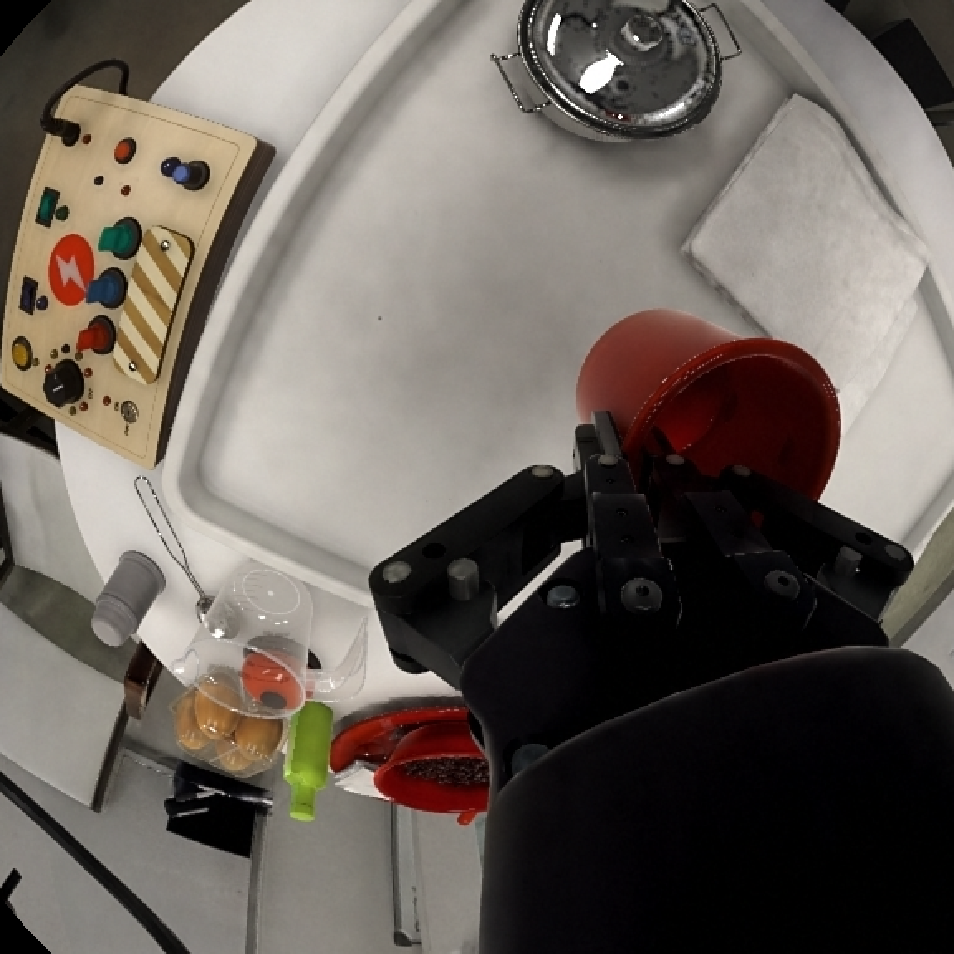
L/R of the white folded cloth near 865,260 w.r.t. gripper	right
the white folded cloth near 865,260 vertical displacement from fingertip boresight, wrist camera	8.1 centimeters up
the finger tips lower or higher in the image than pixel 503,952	higher
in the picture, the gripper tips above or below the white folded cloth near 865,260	below
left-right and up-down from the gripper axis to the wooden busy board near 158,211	21.0 centimeters left, 10.9 centimeters up
